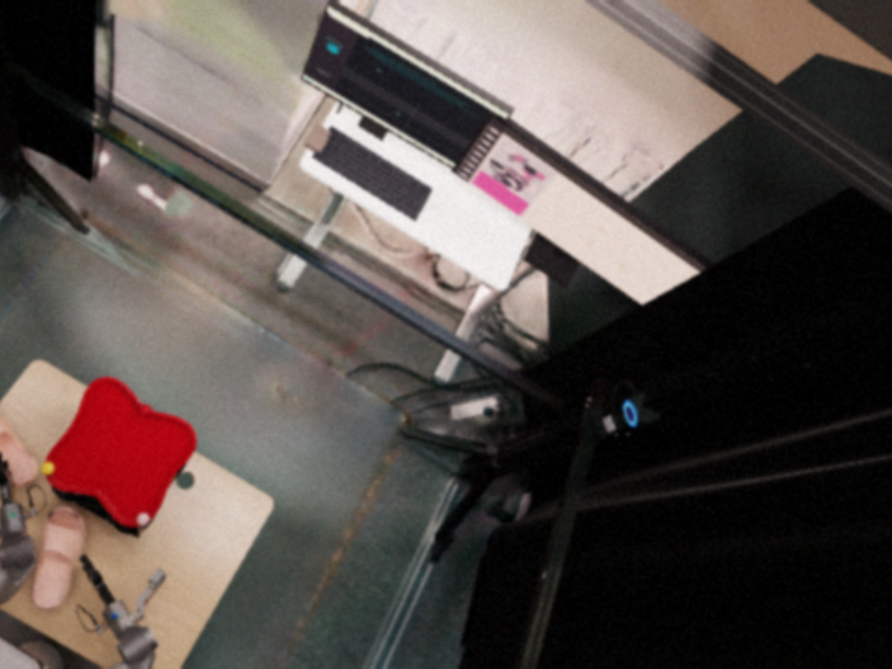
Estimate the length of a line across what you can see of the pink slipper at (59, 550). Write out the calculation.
Physical size ≈ 25.9 cm
Edge pixels: (48, 609), (68, 507)
Size in pixels = √((68 − 48)² + (609 − 507)²) = 104 px
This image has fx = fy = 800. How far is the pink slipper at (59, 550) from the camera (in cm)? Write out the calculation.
Distance from the camera = focal length × physical size / size in pixels = 800 × 25.9 / 104 = 199.2 cm
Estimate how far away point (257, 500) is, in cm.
231.2
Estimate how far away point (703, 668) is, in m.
1.79
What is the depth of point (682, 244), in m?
2.38
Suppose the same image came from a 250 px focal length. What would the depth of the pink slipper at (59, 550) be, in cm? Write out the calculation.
Distance from the camera = focal length × physical size / size in pixels = 250 × 25.9 / 104 = 62.3 cm
